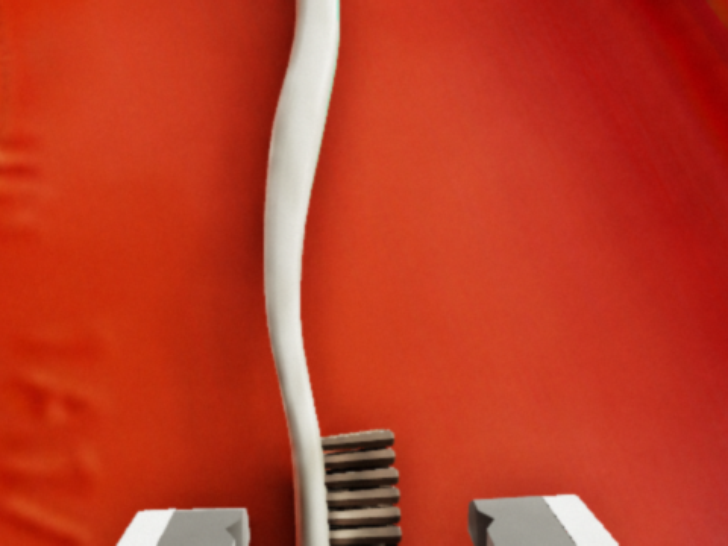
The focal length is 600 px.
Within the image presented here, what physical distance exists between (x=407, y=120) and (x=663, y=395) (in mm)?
66

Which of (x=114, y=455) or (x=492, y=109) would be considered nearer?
(x=114, y=455)

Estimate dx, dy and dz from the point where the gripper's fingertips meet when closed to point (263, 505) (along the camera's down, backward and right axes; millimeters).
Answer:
(-3, -7, -15)

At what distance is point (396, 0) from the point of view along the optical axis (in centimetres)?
11.9

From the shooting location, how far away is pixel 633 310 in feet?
0.354

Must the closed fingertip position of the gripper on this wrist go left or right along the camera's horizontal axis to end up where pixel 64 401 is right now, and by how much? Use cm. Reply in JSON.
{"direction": "left", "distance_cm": 4.8}

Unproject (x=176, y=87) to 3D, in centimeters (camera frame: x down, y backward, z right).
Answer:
(-3.4, -11.1, -3.5)

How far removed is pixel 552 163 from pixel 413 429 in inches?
2.18

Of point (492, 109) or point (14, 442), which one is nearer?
point (14, 442)

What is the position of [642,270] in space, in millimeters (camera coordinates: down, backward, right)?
(0, -110, 50)

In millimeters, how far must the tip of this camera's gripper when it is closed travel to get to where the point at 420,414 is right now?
23

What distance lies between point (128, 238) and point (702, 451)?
10.4cm

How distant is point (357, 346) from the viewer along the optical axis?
10.2 cm

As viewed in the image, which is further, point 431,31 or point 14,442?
point 431,31

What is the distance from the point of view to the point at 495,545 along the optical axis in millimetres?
72

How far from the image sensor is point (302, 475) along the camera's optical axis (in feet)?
0.281

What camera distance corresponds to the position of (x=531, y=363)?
0.342ft

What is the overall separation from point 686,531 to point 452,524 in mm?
38

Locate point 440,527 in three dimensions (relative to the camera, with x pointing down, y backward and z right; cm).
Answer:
(4.1, -9.7, 1.2)

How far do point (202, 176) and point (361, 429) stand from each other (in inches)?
2.06

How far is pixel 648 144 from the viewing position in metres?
0.116

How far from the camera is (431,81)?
0.379 feet

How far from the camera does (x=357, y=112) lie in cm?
11.3

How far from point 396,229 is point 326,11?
3.9 cm
